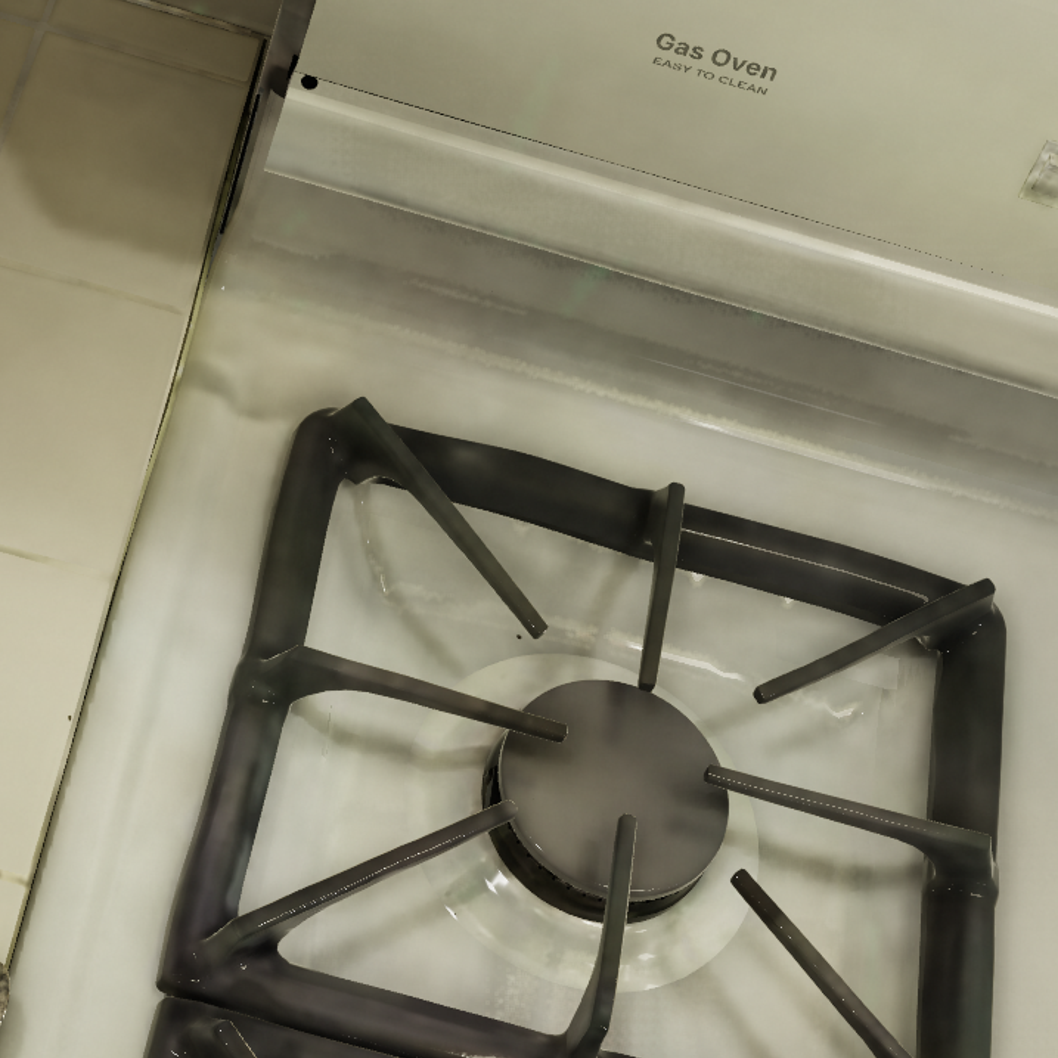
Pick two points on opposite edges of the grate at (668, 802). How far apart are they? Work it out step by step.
Actual span ≈ 26.6 cm
Edge pixels: (228, 687), (998, 889)
Span in the image = √((998 − 228)² + (889 − 687)²) = 796 px
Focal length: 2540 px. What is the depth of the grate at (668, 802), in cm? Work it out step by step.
Distance = focal length × actual span / span in the image = 2540 × 26.6 / 796 = 84.9 cm
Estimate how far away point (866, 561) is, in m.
0.91
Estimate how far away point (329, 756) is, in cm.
86.1
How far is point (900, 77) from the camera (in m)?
0.77
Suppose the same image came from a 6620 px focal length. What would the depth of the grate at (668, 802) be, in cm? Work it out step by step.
Distance = focal length × actual span / span in the image = 6620 × 26.6 / 796 = 221.2 cm
